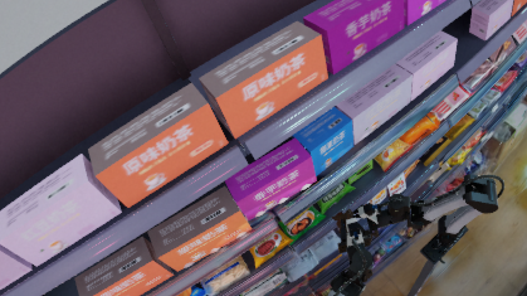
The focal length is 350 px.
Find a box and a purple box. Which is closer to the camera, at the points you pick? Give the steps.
Box: at (286, 71), depth ≈ 77.5 cm
Purple box: at (286, 165), depth ≈ 100.1 cm
Depths: 77.5 < 100.1
Closer to the camera: box
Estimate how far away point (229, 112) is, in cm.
75.5
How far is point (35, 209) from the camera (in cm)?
63.6
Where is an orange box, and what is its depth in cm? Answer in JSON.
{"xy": [219, 209], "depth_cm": 95.8}
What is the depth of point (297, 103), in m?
0.83
